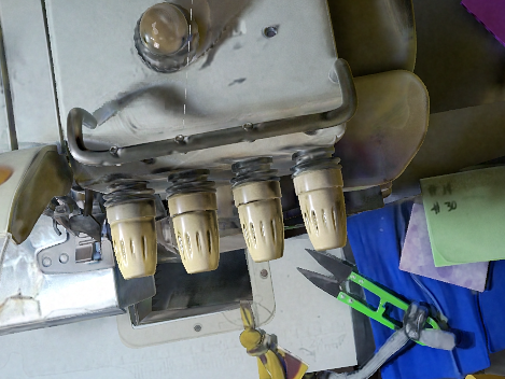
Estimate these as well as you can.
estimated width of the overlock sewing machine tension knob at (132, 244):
1.9 centimetres
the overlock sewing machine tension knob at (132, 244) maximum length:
3.4 centimetres
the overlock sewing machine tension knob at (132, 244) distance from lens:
19.8 centimetres
